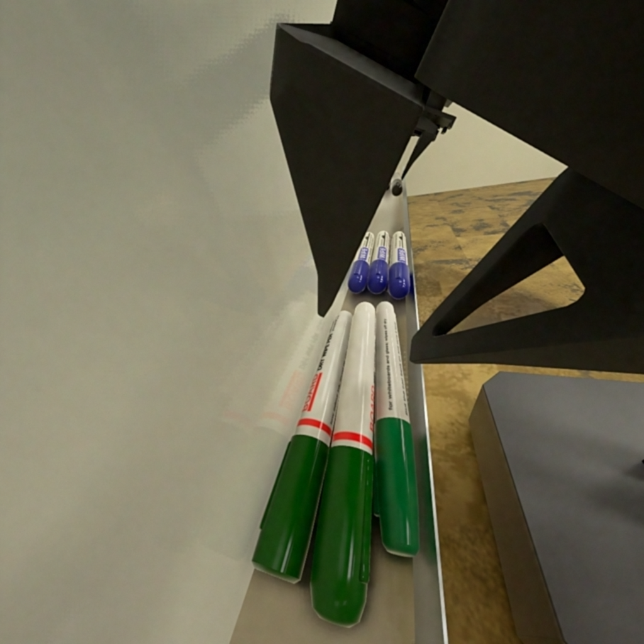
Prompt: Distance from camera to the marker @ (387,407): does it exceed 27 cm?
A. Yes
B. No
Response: B

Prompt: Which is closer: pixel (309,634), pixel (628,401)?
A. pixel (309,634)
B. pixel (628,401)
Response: A

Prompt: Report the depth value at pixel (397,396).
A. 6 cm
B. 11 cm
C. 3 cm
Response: B

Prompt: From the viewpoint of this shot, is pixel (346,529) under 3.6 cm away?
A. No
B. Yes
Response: A

